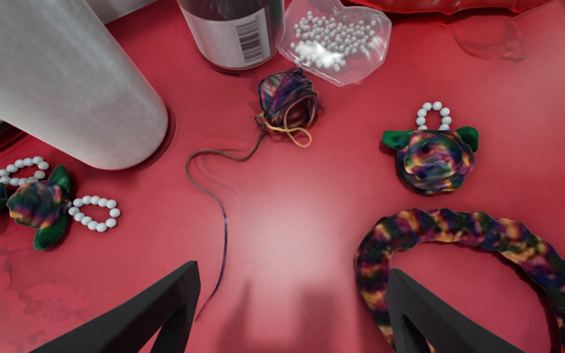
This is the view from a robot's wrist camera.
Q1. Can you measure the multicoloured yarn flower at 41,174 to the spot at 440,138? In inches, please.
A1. Around 12.3in.

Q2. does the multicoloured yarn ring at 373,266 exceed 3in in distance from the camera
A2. yep

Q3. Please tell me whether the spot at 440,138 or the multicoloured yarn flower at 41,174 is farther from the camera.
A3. The multicoloured yarn flower at 41,174, it's more distant.

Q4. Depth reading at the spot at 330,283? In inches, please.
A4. Approximately 7.9in.

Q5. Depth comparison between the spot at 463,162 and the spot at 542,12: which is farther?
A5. the spot at 542,12

